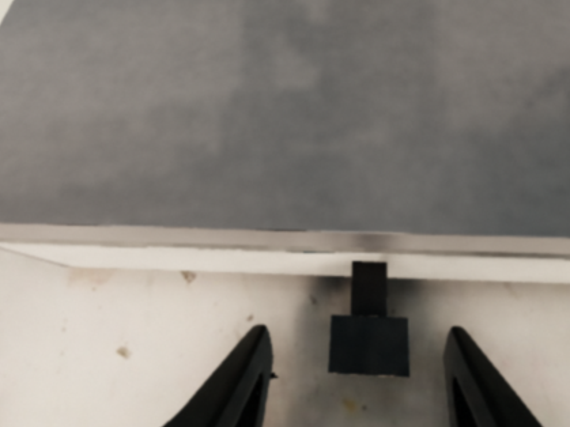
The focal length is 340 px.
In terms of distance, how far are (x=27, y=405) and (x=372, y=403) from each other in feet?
0.374

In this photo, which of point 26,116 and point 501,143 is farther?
point 26,116

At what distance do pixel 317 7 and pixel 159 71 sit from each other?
49mm

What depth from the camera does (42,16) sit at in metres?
0.119

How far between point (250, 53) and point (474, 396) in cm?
10.3

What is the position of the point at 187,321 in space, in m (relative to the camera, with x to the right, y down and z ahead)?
(-0.033, 0.038, 0.129)

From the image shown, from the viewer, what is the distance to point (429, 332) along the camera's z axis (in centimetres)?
10.9

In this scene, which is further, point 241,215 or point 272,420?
point 272,420

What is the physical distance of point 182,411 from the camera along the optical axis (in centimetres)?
7.0

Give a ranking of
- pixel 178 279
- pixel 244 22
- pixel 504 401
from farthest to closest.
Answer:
pixel 178 279 → pixel 244 22 → pixel 504 401

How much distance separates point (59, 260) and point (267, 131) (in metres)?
0.087

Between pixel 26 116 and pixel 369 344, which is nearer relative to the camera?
pixel 369 344

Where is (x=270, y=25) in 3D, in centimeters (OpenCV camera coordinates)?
(-0.3, -5.5, 10.2)

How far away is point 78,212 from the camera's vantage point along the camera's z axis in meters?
0.090

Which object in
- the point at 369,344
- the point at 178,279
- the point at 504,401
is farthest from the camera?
the point at 178,279

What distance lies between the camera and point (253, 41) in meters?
0.100

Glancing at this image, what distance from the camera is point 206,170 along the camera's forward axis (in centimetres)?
8.7

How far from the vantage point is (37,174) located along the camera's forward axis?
96 mm

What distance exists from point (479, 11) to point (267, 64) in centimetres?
6.3

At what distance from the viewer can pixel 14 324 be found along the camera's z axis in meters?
0.142

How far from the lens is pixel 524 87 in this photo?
78 millimetres

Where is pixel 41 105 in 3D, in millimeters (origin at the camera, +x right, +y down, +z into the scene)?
(-64, -29, 105)

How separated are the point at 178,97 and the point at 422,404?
117 millimetres
